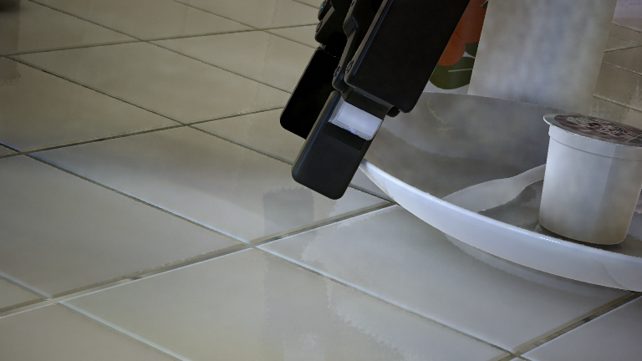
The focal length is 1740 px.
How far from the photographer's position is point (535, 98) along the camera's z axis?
838mm

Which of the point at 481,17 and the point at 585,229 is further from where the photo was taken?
the point at 481,17

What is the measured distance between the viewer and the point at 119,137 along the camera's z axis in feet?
2.42

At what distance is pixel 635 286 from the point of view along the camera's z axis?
0.64 metres

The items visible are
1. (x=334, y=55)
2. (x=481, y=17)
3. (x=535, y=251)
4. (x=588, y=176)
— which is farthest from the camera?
(x=481, y=17)

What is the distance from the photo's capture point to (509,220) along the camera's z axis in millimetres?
713

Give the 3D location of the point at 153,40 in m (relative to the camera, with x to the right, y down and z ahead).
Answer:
(-0.090, -0.075, 0.935)

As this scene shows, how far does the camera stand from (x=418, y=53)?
624 mm

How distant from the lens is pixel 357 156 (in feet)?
2.16

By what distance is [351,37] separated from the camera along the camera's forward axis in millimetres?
655

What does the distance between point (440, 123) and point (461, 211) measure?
16.5 centimetres

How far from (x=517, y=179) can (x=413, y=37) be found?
0.13m

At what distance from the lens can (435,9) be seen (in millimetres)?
622

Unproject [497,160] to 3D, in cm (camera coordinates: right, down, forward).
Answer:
(8.0, -0.9, 78.5)

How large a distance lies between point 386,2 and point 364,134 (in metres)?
0.05

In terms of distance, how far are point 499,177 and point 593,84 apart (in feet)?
0.35

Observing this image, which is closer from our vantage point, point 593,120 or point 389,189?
point 389,189
